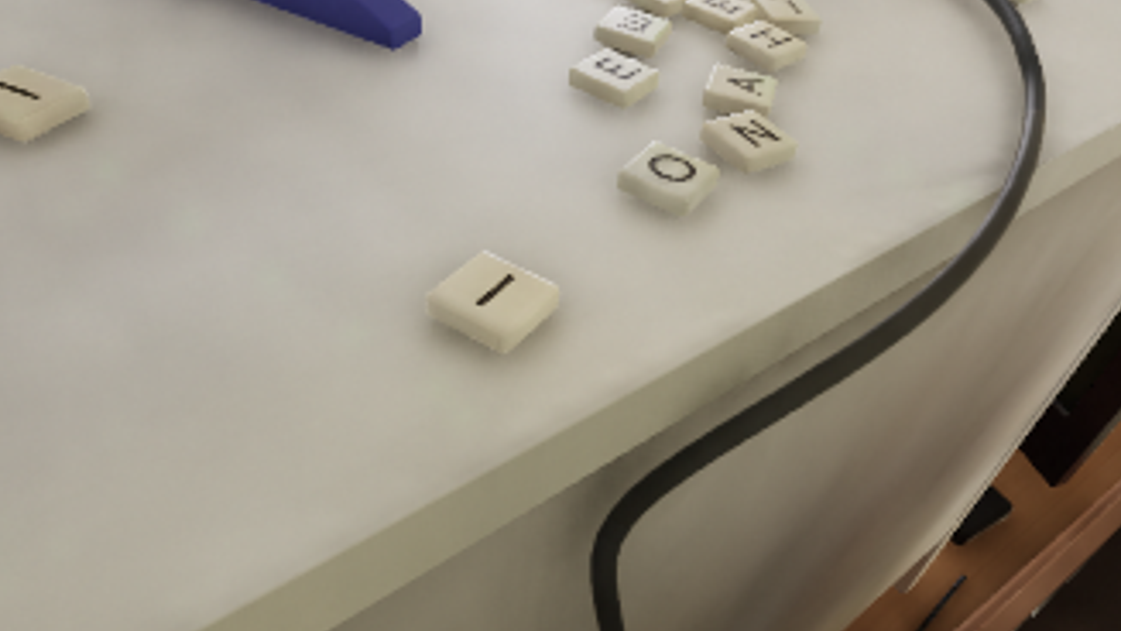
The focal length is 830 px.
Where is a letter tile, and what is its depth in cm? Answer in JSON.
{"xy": [649, 169], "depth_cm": 19.2}
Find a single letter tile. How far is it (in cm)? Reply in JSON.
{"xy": [25, 111], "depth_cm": 17.1}
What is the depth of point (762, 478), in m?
0.27
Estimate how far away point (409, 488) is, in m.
0.13
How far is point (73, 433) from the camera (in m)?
0.13
